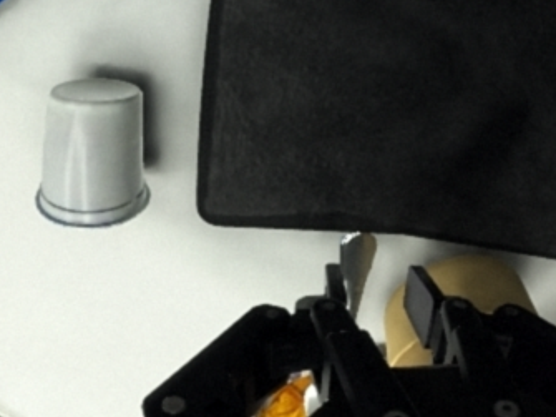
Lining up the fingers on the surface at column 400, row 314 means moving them 0.021 metres to the right and 0.029 metres down.
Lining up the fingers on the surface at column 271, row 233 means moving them 0.048 metres to the left and 0.014 metres up.
